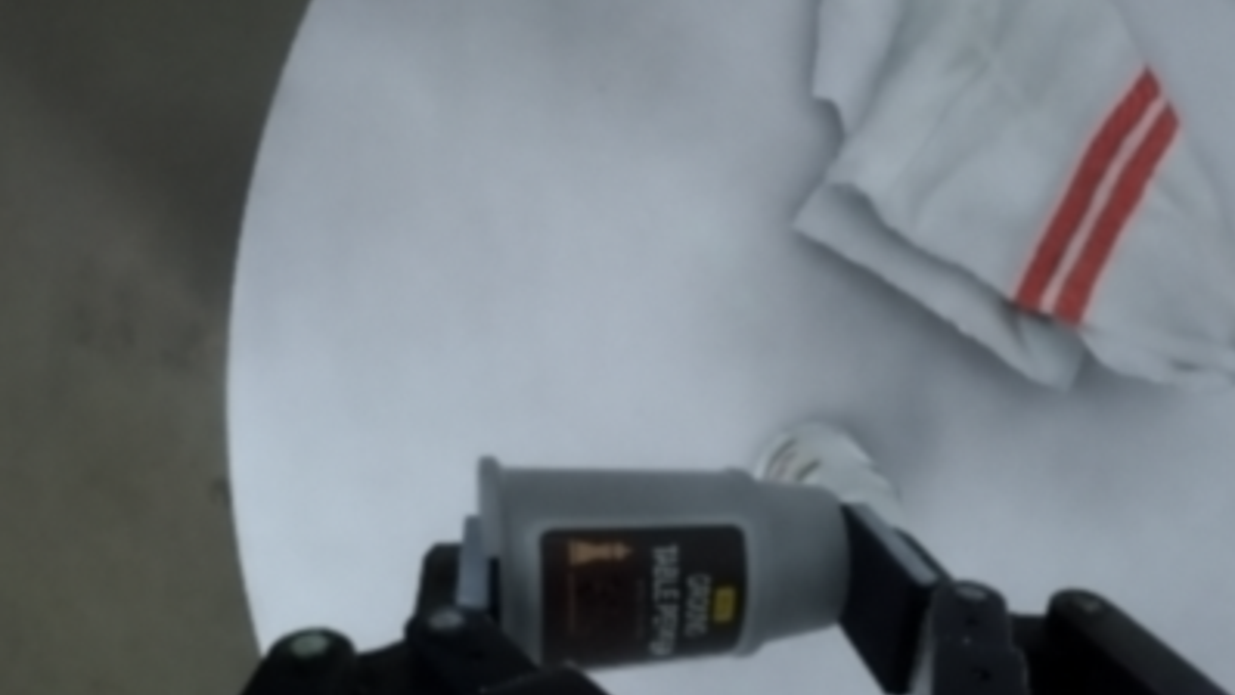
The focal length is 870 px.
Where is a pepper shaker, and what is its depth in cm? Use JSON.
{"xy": [591, 587], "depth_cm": 14.3}
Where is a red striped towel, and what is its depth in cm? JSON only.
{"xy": [963, 206], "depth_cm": 25.4}
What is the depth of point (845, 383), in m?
0.297
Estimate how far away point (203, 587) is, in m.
1.143
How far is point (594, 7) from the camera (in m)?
0.280
